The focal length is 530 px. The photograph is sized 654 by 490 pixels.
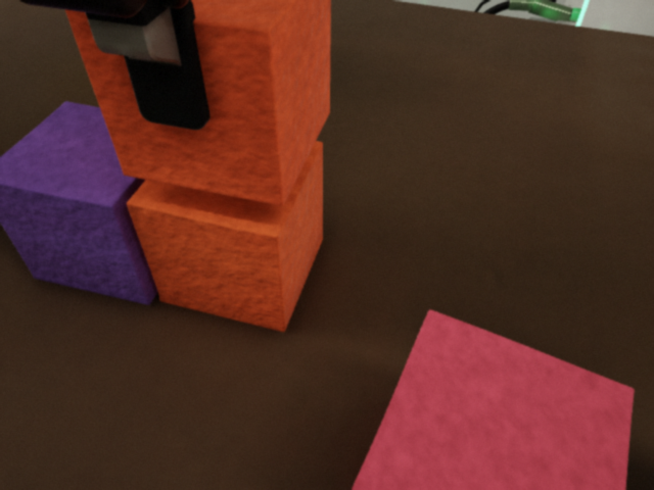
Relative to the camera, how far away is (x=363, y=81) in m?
0.39

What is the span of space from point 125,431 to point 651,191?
0.998ft

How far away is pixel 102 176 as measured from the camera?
21.3 cm

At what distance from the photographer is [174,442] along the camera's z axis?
200 mm

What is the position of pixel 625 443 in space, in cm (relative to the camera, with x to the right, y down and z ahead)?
(7.9, 5.2, 13.9)

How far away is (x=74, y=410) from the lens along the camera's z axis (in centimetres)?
20.9

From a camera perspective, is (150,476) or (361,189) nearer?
(150,476)

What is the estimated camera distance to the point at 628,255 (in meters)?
0.27

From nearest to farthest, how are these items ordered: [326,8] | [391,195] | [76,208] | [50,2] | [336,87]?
[50,2]
[326,8]
[76,208]
[391,195]
[336,87]

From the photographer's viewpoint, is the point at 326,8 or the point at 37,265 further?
the point at 37,265

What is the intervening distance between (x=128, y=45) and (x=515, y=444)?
0.465ft

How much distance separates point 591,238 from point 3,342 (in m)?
0.29

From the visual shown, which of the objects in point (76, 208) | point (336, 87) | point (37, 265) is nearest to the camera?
point (76, 208)

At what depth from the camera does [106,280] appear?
9.37 inches

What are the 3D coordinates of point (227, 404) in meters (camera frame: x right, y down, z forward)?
(-0.040, 0.064, 0.211)

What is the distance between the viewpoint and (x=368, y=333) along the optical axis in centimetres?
23.6

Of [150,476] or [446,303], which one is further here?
[446,303]

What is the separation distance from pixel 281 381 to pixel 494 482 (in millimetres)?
106

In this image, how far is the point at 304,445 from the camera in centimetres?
20.0

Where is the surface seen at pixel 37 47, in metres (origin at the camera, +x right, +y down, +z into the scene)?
(-0.232, -0.158, 0.422)

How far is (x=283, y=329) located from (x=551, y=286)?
131 millimetres

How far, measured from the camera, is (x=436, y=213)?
11.47 inches

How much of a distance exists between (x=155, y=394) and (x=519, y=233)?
0.646 feet
